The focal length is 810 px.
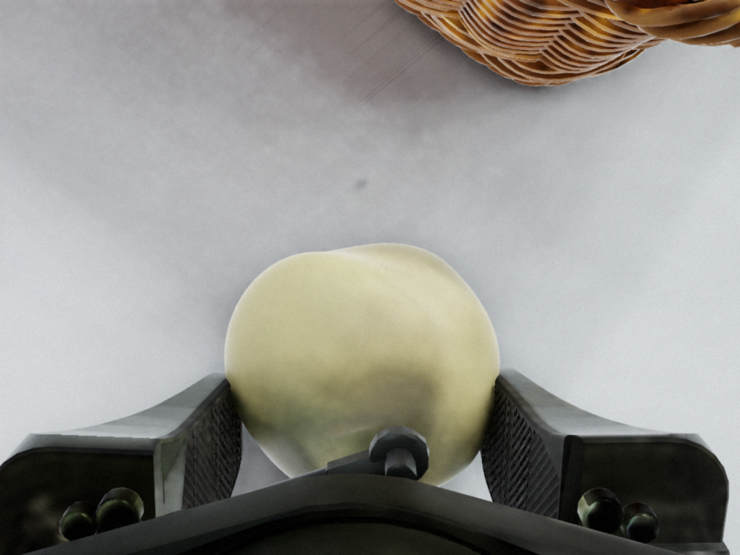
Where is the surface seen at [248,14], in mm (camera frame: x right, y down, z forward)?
(-37, -80, 245)

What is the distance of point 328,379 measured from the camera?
153 mm

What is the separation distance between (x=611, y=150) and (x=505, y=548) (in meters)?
0.162

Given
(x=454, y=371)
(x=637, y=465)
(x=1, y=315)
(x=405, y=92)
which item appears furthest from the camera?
(x=405, y=92)

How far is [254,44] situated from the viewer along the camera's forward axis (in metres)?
0.242

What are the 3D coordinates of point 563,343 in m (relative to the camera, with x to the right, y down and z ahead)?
(0.052, 0.018, 0.216)

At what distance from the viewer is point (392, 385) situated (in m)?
0.154

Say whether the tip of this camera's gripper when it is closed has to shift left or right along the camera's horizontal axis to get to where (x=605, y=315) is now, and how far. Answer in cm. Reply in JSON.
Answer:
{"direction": "right", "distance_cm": 6.5}

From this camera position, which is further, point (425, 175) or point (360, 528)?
point (425, 175)

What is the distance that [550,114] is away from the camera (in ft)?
0.774

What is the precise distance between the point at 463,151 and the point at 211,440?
116mm

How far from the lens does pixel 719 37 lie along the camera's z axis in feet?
0.462

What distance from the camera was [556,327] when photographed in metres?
0.218

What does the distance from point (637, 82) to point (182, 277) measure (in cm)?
14.3

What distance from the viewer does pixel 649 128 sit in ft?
0.770

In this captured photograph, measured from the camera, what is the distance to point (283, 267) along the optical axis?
0.541 ft

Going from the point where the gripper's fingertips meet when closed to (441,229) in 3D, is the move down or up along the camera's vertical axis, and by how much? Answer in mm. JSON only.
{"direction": "up", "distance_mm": 45}

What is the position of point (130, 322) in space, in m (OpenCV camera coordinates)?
(-0.064, 0.012, 0.217)

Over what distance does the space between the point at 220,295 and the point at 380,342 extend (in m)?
0.081

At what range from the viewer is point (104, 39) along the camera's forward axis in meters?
0.242

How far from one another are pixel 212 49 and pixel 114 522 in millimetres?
167

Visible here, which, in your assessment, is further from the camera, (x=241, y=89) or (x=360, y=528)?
(x=241, y=89)

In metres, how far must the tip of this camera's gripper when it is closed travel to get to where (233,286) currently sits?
0.054

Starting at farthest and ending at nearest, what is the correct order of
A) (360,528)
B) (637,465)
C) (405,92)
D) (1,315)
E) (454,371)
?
(405,92), (1,315), (454,371), (637,465), (360,528)

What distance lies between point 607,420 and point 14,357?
15.4cm

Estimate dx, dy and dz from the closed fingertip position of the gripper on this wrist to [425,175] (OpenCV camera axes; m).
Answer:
(0.017, -0.060, 0.038)
